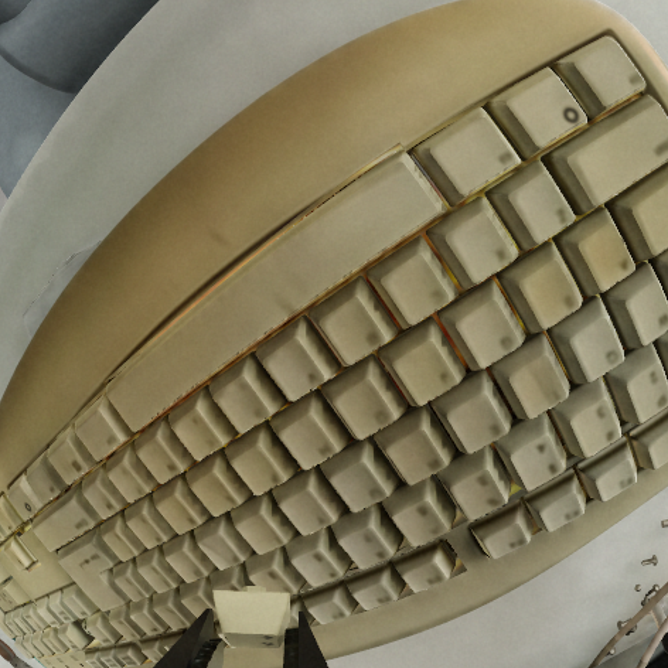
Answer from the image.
Can you tell me the distance from the gripper's fingers to the cream keyboard seen at column 419, row 447? (in inches) Reply in plain English.
Around 2.4 inches to the cream keyboard seen at column 419, row 447.
